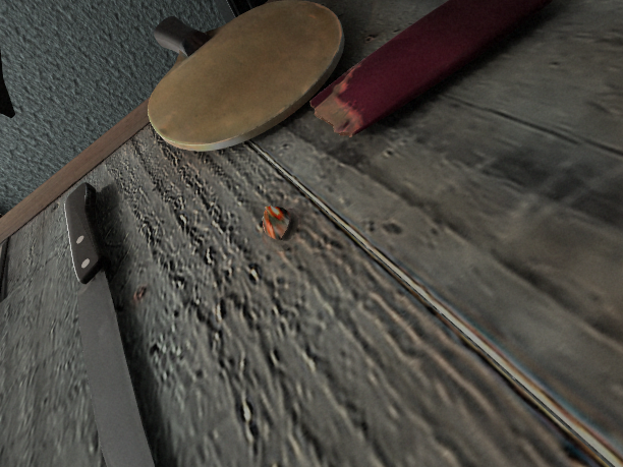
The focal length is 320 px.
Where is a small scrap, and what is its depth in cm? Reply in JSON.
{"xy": [277, 222], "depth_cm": 14.1}
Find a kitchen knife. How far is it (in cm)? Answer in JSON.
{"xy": [117, 417], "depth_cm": 12.3}
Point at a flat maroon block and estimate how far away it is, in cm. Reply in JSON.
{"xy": [385, 95], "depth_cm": 14.8}
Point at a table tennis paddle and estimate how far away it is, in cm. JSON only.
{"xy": [266, 79], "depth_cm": 20.8}
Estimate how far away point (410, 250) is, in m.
0.115
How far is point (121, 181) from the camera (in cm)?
24.0
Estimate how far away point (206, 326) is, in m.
0.134
